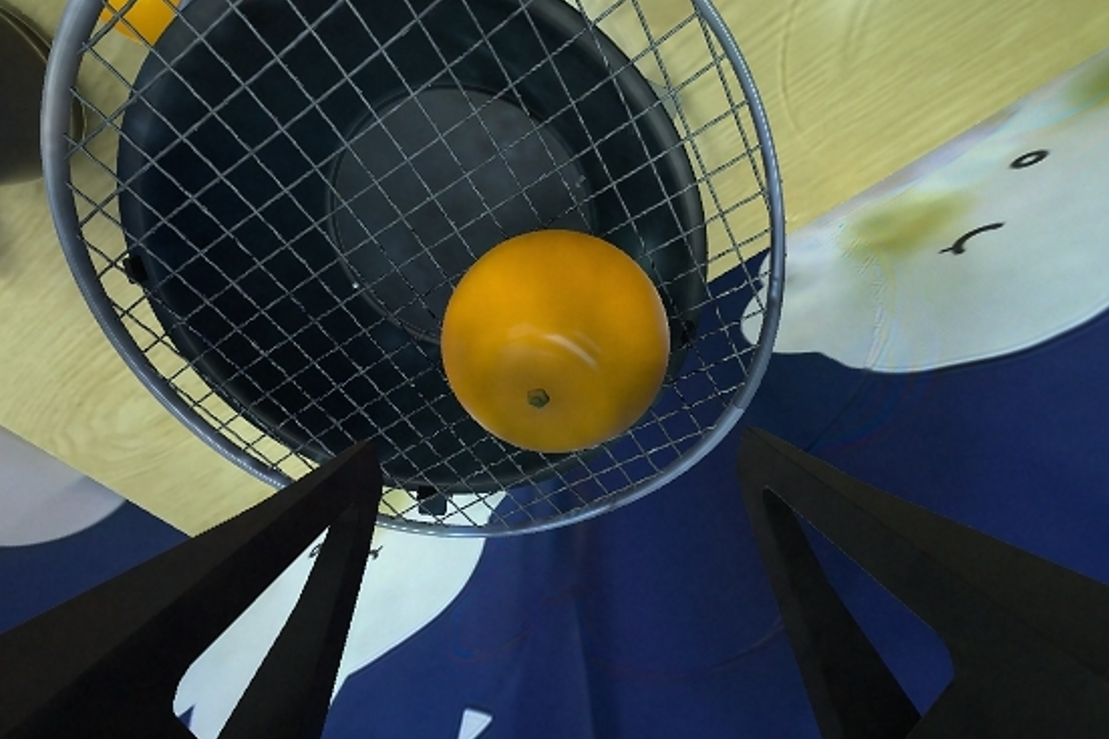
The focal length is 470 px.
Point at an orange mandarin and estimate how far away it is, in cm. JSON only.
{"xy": [562, 335], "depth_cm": 12.4}
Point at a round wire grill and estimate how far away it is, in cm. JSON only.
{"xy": [73, 240], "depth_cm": 16.5}
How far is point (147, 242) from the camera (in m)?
0.178
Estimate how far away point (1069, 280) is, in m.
0.210
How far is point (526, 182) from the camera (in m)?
0.258
